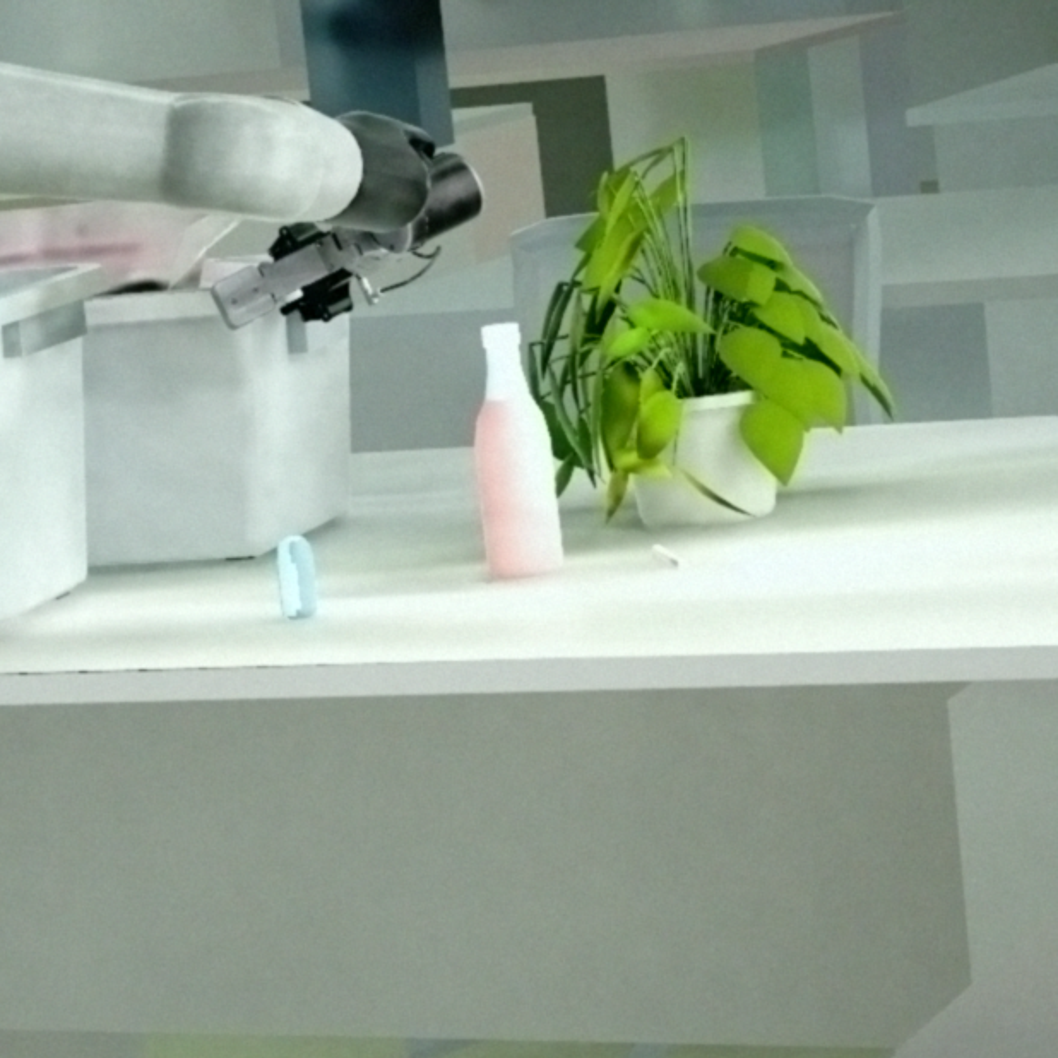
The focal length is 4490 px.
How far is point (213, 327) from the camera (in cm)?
385.4
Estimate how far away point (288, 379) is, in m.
3.920
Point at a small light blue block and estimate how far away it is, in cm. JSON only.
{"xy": [291, 569], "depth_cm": 356.4}
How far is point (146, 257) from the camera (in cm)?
386.4
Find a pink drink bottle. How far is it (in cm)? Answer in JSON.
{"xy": [516, 420], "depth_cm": 361.8}
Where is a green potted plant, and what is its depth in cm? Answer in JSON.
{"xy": [711, 428], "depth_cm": 377.1}
